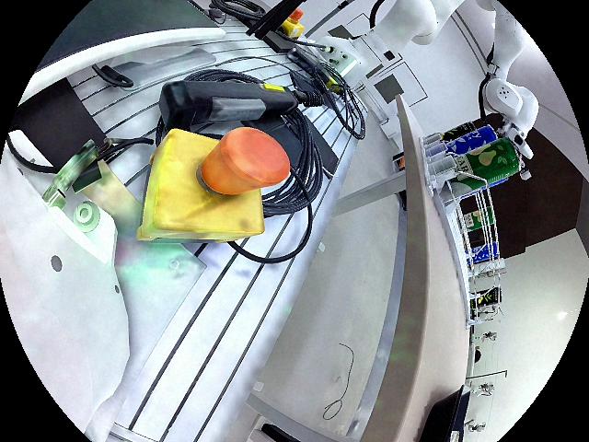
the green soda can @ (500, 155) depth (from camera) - 15.6 cm
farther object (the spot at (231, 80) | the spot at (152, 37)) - the spot at (231, 80)
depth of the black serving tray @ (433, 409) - 9.0 cm
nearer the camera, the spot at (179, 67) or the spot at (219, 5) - the spot at (179, 67)
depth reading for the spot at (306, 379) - 102.1 cm
